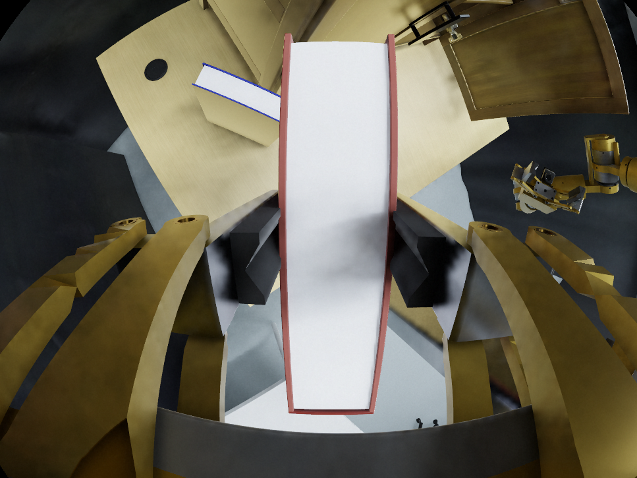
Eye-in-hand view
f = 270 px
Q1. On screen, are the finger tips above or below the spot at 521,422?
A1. Above.

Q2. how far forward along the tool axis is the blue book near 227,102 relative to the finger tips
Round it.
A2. Approx. 10 inches.

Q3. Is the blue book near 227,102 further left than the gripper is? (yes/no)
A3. Yes.

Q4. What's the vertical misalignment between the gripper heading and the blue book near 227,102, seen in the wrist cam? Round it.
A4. 4 inches up.

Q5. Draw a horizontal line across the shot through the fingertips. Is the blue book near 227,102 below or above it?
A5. Above.

